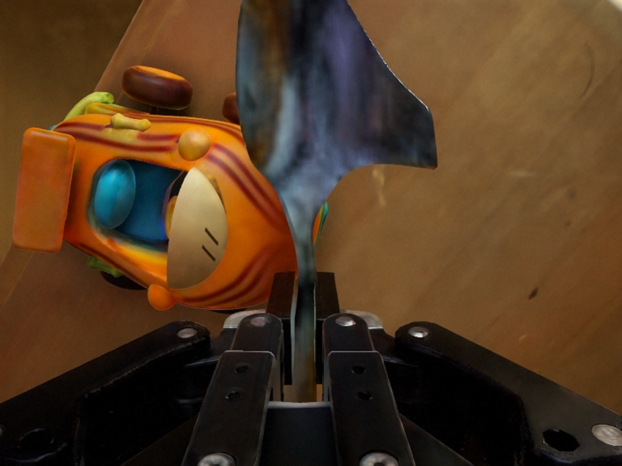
In this photo, of point (607,436) and point (320,222), the more distant one is point (320,222).
The actual distance between point (320,222) and point (242,202) is close to 5 centimeters.
Point (404,346) lies at roughly 13 centimeters from the camera.
Measured from the camera, point (424,112) is 14 centimeters away.
Given point (25,460) and point (466,401), the farther one from the lens is point (466,401).
